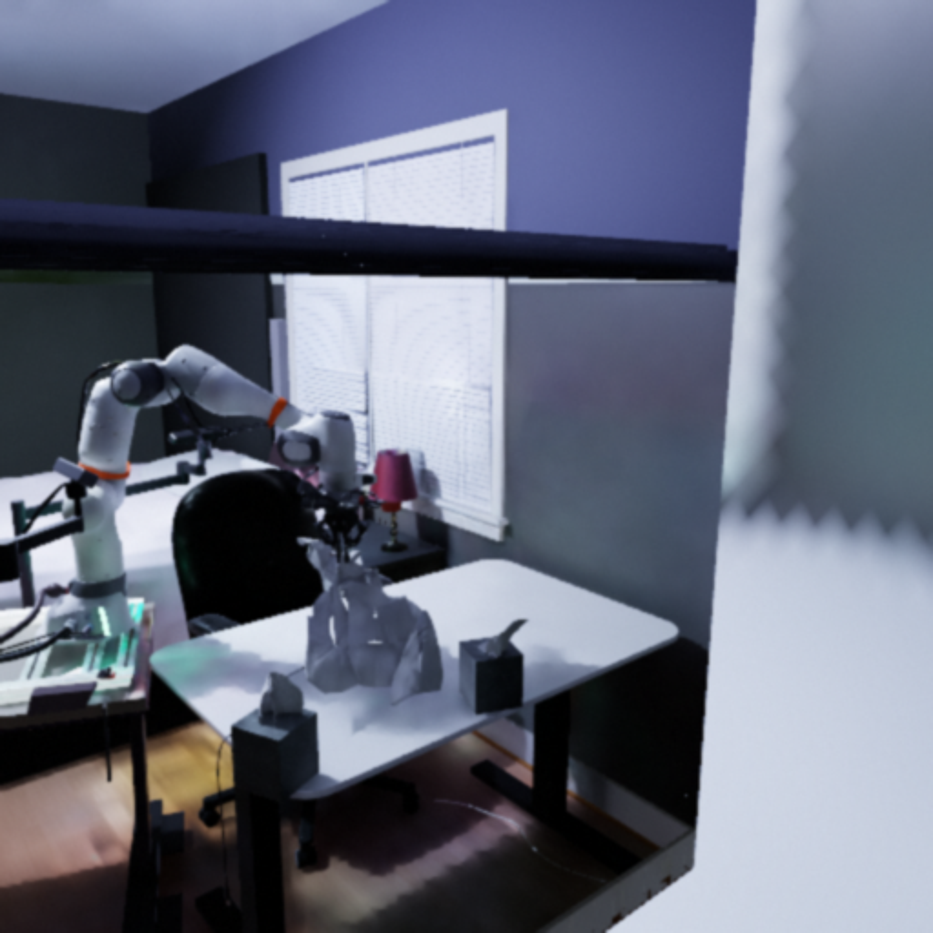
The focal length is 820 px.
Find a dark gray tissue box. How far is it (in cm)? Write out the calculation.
Pixel: (491, 687)
Edge pixels: (459, 676), (522, 676)
Apparent size = 522 - 459 = 63 px
Actual size: about 14.5 cm
Depth = focal length * actual size / apparent size = 820 * 14.5 / 63 = 188.7 cm
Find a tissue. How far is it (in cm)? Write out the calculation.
Pixel: (287, 697)
Edge pixels: (260, 692), (303, 706)
Apparent size = sqrt((303 - 260)^2 + (706 - 692)^2) = 45 px
Actual size: about 8.4 cm
Depth = focal length * actual size / apparent size = 820 * 8.4 / 45 = 153.1 cm
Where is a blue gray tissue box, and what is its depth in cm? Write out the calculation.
Pixel: (294, 749)
Edge pixels: (233, 755), (318, 755)
Apparent size = 318 - 233 = 85 px
Actual size: about 15.4 cm
Depth = focal length * actual size / apparent size = 820 * 15.4 / 85 = 148.6 cm
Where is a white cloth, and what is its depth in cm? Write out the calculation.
Pixel: (359, 627)
Edge pixels: (308, 624), (429, 617)
Apparent size = sqrt((429 - 308)^2 + (624 - 617)^2) = 121 px
Actual size: about 27.2 cm
Depth = focal length * actual size / apparent size = 820 * 27.2 / 121 = 184.3 cm
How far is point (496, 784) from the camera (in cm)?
271.2
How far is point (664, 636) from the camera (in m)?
2.161
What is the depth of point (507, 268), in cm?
155.1
